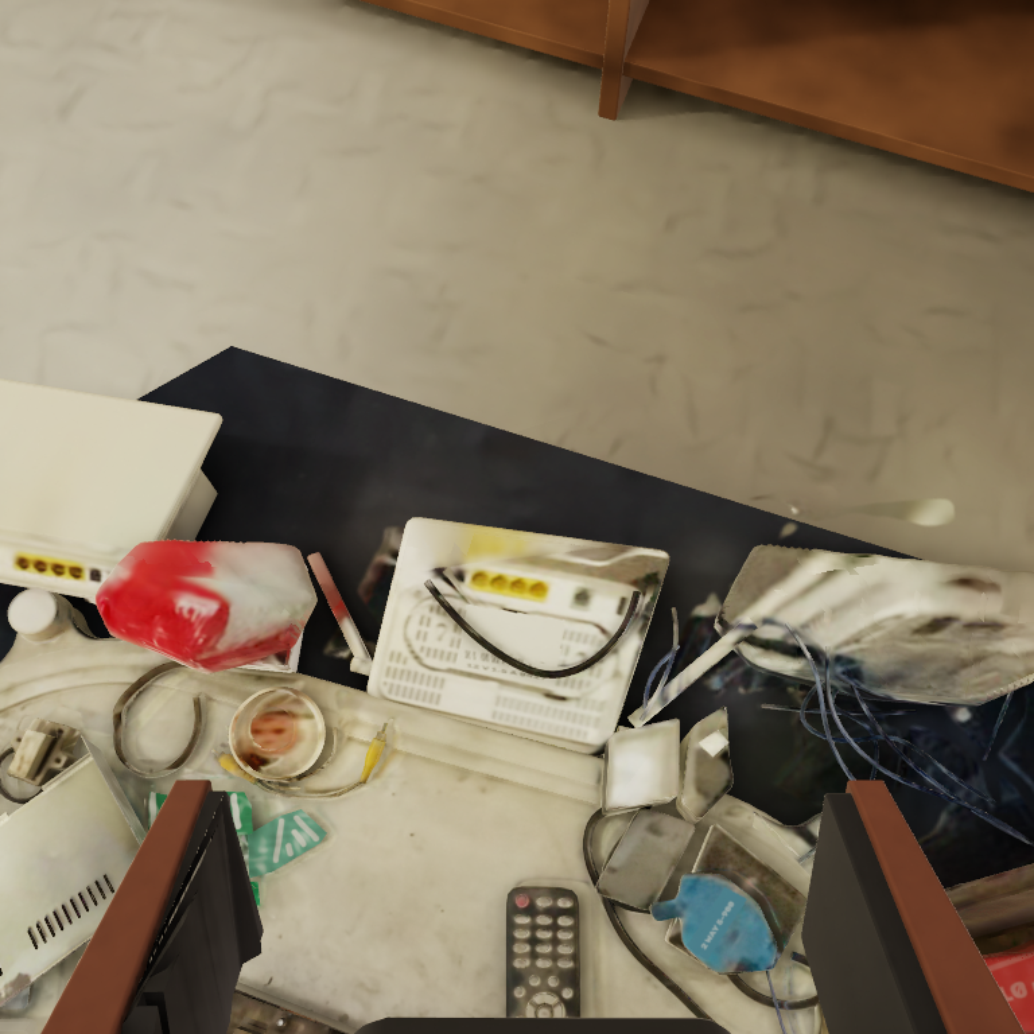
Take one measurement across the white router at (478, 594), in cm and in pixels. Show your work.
Real span ≈ 15.7 cm
Edges: (446, 716), (497, 527)
Span in pixels = √((497 − 446)² + (716 − 527)²) = 196 px
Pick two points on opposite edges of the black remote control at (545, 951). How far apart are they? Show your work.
Real span ≈ 5.5 cm
Edges: (506, 951), (580, 951)
Span in pixels = 580 − 506 = 74 px
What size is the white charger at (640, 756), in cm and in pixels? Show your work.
Real span ≈ 5.9 cm
Edges: (640, 727), (640, 807)
Span in pixels = 807 − 727 = 80 px
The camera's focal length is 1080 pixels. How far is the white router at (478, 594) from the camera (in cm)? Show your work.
Depth = focal length × real span ÷ span in pixels = 1080 × 15.7 ÷ 196 = 86.5 cm
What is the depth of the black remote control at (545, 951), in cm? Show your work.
Depth = focal length × real span ÷ span in pixels = 1080 × 5.5 ÷ 74 = 80.3 cm
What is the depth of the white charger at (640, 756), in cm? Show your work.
Depth = focal length × real span ÷ span in pixels = 1080 × 5.9 ÷ 80 = 79.7 cm
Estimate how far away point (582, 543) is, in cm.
86.6
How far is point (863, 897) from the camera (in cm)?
11.6
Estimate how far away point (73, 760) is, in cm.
84.9
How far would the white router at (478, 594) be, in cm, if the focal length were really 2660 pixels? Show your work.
Depth = focal length × real span ÷ span in pixels = 2660 × 15.7 ÷ 196 = 213.1 cm
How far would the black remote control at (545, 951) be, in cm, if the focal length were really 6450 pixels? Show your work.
Depth = focal length × real span ÷ span in pixels = 6450 × 5.5 ÷ 74 = 479.4 cm
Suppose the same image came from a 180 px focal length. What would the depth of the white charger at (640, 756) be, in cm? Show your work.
Depth = focal length × real span ÷ span in pixels = 180 × 5.9 ÷ 80 = 13.3 cm
